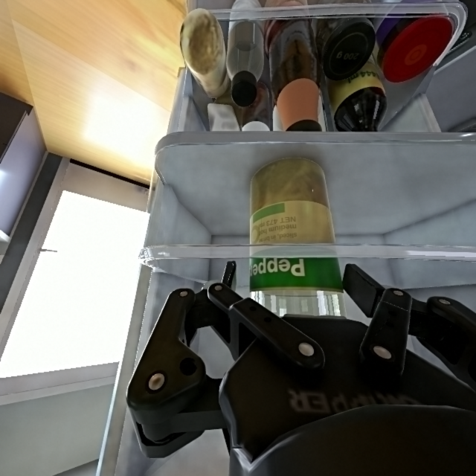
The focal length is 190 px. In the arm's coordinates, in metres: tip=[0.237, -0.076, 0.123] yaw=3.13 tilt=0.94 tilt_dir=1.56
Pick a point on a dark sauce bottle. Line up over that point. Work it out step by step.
Dark sauce bottle: pixel (285, 44)
Where the gripper would land: (281, 186)
Error right in the image: about 0.005 m
Error up in the image: about 0.035 m
Image right, in the arm's axes = (cos(yaw), sin(yaw)) = (cos(3.13), sin(3.13)) = (-1.000, 0.012)
Image up, in the arm's axes = (-sin(yaw), cos(yaw)) = (-0.012, -1.000)
Move = error right * image right + error up * image up = 0.005 * (-1.000, 0.012) + 0.035 * (-0.012, -1.000) = (-0.005, -0.035) m
New position = tip + move = (0.237, -0.076) + (-0.005, -0.035) = (0.232, -0.111) m
Distance to move = sqrt((-0.005)^2 + (-0.035)^2) = 0.035 m
Lined up to begin with (within 0.02 m)? 0.035 >= 0.02, so no
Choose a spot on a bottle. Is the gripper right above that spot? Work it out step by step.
Bottle: pixel (243, 77)
Where the gripper would land: (281, 186)
Error right in the image: about -0.041 m
Error up in the image: about 0.027 m
Image right, in the arm's axes = (cos(yaw), sin(yaw)) = (cos(3.13), sin(3.13)) = (-1.000, 0.012)
Image up, in the arm's axes = (-sin(yaw), cos(yaw)) = (-0.012, -1.000)
Move = error right * image right + error up * image up = -0.041 * (-1.000, 0.012) + 0.027 * (-0.012, -1.000) = (0.041, -0.027) m
New position = tip + move = (0.237, -0.076) + (0.041, -0.027) = (0.278, -0.103) m
Distance to move = sqrt(0.041^2 + (-0.027)^2) = 0.049 m
Lined up (within 0.02 m)? 0.049 >= 0.02, so no
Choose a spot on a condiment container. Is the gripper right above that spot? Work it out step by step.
Condiment container: pixel (203, 33)
Where the gripper would land: (281, 186)
Error right in the image: about -0.086 m
Error up in the image: about 0.047 m
Image right, in the arm's axes = (cos(yaw), sin(yaw)) = (cos(3.13), sin(3.13)) = (-1.000, 0.012)
Image up, in the arm's axes = (-sin(yaw), cos(yaw)) = (-0.012, -1.000)
Move = error right * image right + error up * image up = -0.086 * (-1.000, 0.012) + 0.047 * (-0.012, -1.000) = (0.085, -0.048) m
New position = tip + move = (0.237, -0.076) + (0.085, -0.048) = (0.322, -0.124) m
Distance to move = sqrt(0.085^2 + (-0.048)^2) = 0.098 m
Lined up (within 0.02 m)? 0.098 >= 0.02, so no
